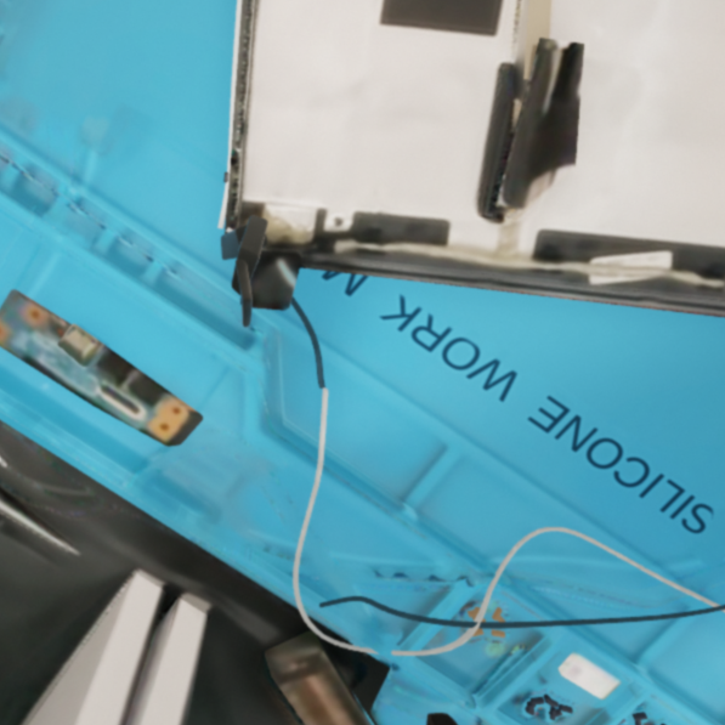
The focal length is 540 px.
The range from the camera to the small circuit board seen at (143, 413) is 0.18 m.
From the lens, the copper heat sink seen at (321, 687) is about 0.22 m away.
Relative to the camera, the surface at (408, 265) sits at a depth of 0.18 m.
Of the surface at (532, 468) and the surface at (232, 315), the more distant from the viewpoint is the surface at (532, 468).
